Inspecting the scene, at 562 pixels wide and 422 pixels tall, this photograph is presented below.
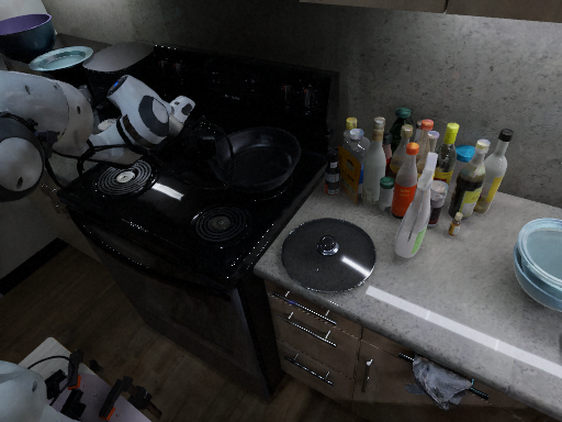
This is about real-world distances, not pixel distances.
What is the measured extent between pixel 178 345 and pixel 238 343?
716 millimetres

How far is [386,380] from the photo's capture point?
109.6 centimetres

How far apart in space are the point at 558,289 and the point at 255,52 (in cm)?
113.7

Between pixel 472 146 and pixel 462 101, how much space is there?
14.0cm

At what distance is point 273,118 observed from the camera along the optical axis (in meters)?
1.306

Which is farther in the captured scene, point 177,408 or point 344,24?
point 177,408

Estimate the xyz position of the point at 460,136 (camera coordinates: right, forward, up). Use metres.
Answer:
(0.544, 1.107, 0.225)

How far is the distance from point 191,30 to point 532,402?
1.525m

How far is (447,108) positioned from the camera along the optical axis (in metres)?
1.074

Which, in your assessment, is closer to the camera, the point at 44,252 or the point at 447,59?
the point at 447,59

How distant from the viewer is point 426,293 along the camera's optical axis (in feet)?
3.003

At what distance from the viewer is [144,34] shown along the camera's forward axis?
1.555 meters

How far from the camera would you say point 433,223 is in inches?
41.79

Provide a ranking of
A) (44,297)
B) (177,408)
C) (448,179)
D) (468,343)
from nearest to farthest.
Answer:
(468,343) < (448,179) < (177,408) < (44,297)

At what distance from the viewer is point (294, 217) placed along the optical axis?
1149 millimetres

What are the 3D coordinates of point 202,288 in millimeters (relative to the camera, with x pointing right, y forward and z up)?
(-215, 1002, -212)

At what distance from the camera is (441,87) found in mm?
1044
